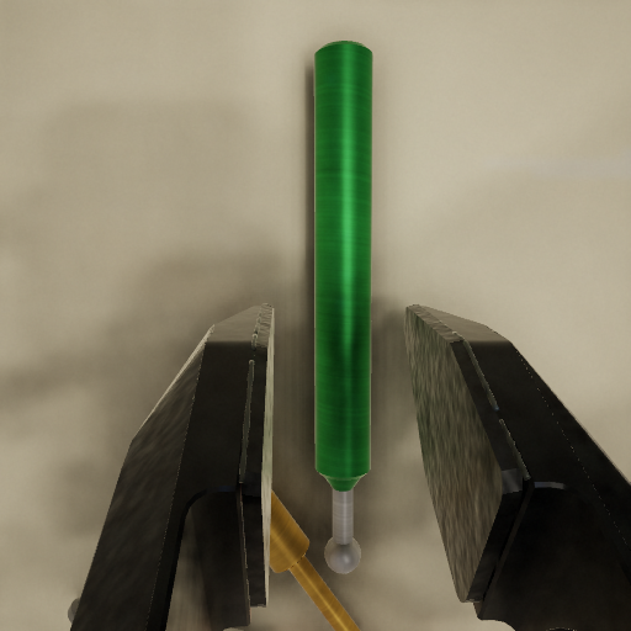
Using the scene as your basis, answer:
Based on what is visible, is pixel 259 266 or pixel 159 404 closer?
pixel 159 404

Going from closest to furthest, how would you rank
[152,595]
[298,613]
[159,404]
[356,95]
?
[152,595]
[159,404]
[356,95]
[298,613]

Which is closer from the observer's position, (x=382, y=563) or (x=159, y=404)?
(x=159, y=404)

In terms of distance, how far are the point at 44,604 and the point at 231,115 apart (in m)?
0.118

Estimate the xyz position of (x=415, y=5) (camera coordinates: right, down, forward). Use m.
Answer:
(0.022, -0.067, 0.116)

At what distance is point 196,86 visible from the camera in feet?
0.376

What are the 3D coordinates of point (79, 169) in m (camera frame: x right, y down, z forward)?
(-0.051, -0.031, 0.115)

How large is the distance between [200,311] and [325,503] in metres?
0.053

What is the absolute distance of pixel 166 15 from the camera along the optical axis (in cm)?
11.3

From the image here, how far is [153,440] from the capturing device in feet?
0.214

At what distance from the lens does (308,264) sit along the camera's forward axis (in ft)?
0.390

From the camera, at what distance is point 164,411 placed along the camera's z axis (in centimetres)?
6.9

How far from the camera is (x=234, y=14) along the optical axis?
114 mm

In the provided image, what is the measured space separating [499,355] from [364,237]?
42mm

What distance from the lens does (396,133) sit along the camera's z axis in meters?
0.118

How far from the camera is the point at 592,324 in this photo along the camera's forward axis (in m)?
0.123

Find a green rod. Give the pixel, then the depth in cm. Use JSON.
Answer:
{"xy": [340, 180], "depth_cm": 10.6}

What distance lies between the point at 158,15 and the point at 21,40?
29 mm
